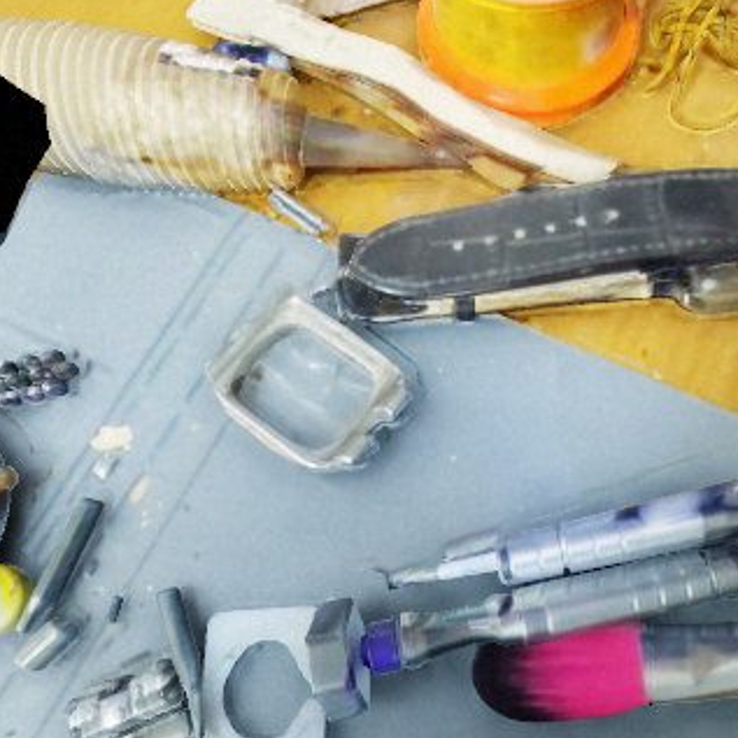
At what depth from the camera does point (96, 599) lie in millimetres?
129

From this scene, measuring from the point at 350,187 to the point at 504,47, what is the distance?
49 millimetres

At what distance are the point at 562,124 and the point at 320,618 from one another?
0.134 metres

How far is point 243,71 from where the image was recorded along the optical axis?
0.484 feet

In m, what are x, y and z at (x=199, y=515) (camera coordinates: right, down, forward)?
(-0.034, 0.033, 0.132)

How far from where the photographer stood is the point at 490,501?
0.387 ft

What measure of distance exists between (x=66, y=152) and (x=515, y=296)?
103 mm

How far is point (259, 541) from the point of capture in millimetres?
126

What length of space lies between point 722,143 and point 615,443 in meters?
0.088

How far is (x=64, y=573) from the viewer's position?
0.129 meters

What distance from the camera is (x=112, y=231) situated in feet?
0.541

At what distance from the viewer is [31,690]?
125mm

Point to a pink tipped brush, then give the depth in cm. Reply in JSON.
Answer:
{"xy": [504, 678], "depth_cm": 9.7}

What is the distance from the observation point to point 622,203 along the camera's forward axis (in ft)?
0.403

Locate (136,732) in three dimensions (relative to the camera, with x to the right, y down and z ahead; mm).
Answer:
(-42, 70, 112)

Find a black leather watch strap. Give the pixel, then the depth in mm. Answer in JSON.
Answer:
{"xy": [485, 264], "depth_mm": 126}

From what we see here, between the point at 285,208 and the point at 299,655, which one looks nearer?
the point at 299,655
